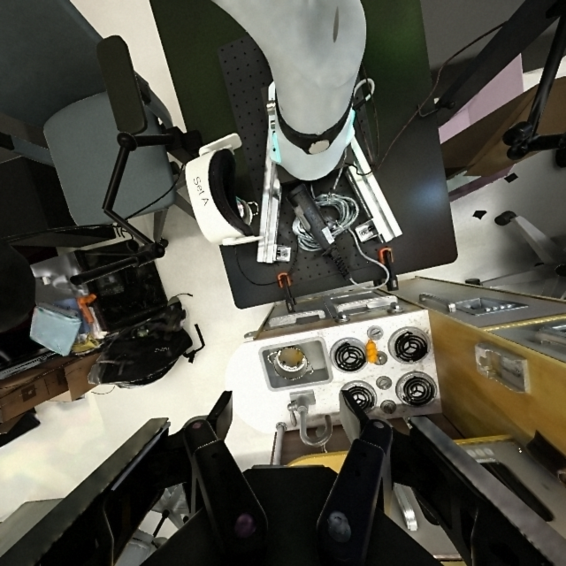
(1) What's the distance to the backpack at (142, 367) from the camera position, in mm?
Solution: 1016
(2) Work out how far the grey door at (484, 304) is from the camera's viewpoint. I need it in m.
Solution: 0.626
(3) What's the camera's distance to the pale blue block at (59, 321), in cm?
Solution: 80.8
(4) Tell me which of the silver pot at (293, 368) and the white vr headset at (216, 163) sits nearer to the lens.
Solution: white vr headset
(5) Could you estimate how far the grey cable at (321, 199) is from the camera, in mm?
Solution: 457
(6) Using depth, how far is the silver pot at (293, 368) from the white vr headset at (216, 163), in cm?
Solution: 73.3
